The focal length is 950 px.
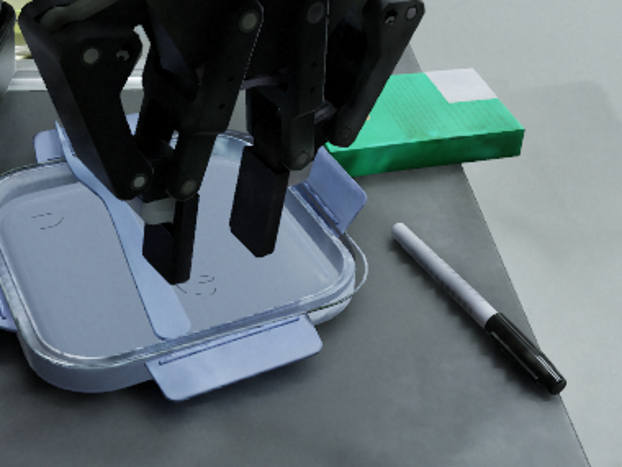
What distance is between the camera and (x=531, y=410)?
1.393 feet

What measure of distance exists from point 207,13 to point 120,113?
0.038 metres

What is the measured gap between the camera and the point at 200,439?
406 millimetres

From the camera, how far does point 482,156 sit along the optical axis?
1.928ft

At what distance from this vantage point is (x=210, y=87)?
11.02 inches

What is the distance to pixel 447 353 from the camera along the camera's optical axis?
0.453 meters

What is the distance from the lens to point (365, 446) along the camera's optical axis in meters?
0.406

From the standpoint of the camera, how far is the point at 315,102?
0.311 metres

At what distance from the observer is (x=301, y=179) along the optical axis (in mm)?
344

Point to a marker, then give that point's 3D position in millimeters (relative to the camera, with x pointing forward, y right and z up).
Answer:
(447, 274), at (483, 70, -21)

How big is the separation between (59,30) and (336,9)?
0.093m

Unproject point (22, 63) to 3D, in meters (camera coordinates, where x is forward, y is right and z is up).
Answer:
(0.668, -0.200, 0.118)

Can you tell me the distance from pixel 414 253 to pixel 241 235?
0.166 meters

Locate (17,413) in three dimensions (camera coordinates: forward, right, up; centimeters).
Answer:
(41.6, -12.6, -7.7)
